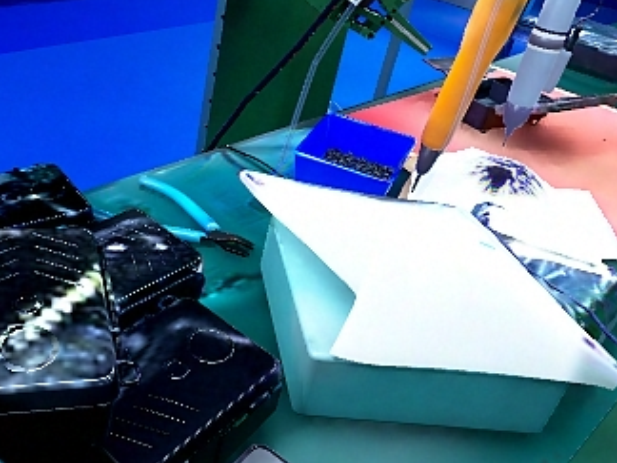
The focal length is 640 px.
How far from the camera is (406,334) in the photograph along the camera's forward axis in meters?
0.392

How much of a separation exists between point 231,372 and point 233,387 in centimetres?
1.1

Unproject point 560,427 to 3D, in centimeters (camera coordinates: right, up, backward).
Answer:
(15.1, -12.1, -47.5)

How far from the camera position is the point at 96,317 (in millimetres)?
299

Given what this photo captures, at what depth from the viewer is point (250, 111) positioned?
0.996m

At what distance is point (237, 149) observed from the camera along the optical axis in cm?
69.6

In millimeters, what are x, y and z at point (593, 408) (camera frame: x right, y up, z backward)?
(178, -114, -498)

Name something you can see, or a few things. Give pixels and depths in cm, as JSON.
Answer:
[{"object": "black case", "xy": [42, 284], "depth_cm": 30.7}]

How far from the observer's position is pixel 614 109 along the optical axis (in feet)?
3.407

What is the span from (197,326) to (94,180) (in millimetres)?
1668

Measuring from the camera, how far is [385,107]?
0.879m

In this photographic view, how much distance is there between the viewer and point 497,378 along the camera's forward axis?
42.4 cm

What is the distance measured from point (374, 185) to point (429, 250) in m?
0.237

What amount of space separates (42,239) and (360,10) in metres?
0.564

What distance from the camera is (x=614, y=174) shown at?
838 mm
